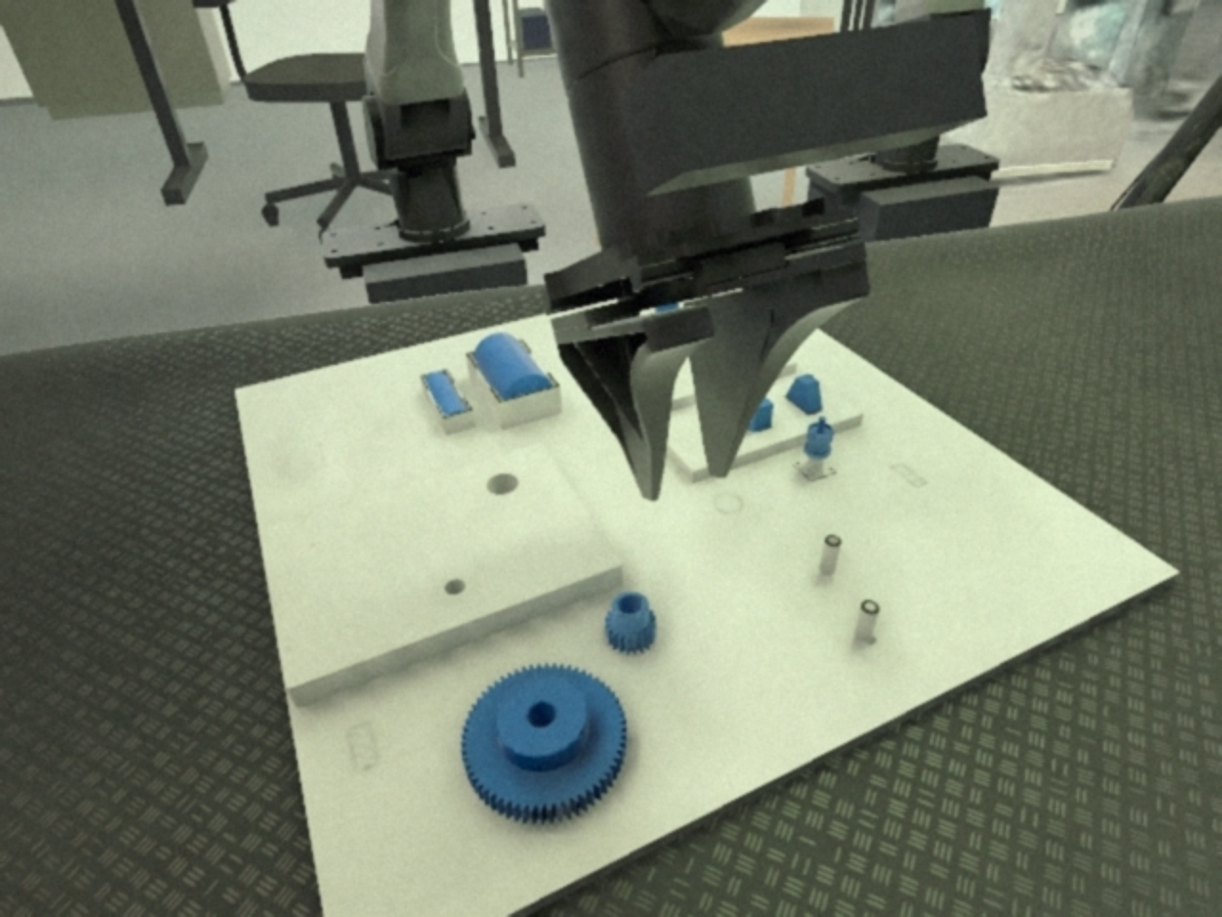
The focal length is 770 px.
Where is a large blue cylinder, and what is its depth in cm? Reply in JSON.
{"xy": [497, 360], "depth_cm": 46.9}
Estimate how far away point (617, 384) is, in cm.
30.3
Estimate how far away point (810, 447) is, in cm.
41.2
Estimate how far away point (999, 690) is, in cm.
31.9
